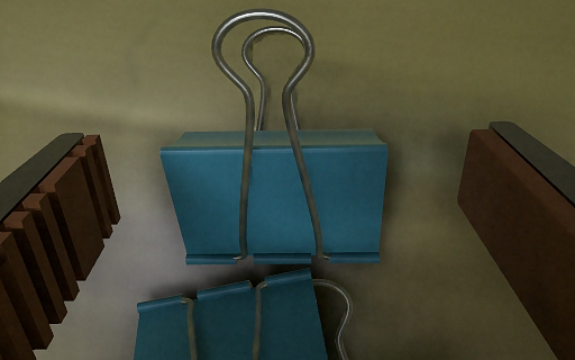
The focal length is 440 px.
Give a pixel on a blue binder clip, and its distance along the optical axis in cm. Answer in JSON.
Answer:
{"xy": [262, 192], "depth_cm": 8.8}

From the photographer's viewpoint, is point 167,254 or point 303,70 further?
point 167,254

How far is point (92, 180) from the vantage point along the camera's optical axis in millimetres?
67

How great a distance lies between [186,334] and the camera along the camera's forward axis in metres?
0.093

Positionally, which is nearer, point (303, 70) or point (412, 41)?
point (303, 70)

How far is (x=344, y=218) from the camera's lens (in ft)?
0.303

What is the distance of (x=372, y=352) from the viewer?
0.100 meters

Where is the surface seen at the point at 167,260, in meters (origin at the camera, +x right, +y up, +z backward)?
(-0.028, -0.019, -0.103)

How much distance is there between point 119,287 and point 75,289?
4.4 centimetres

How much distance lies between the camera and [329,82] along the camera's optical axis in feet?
0.348

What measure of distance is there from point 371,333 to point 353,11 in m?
0.076

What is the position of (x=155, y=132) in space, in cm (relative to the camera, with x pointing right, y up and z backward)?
(-3.2, 1.1, -10.6)

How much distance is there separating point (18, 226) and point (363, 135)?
0.220 ft

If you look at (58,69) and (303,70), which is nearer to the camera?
(303,70)

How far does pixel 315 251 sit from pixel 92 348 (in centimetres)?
5.6

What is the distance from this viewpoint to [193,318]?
9.4 centimetres

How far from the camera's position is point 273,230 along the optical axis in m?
0.094

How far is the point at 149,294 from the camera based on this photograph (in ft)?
0.336
